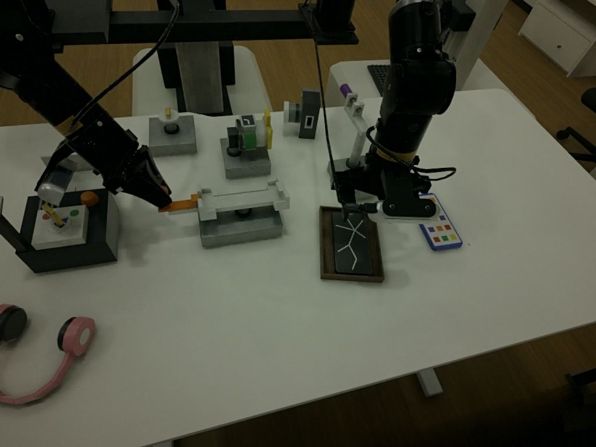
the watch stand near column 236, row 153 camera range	26.0 in
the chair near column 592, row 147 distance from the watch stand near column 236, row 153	81.1 in
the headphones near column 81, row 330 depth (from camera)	17.4 in
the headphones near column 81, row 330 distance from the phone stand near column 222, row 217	9.5 in
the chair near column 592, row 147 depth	73.8 in
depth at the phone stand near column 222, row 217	22.7 in
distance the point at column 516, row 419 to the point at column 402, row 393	14.7 in
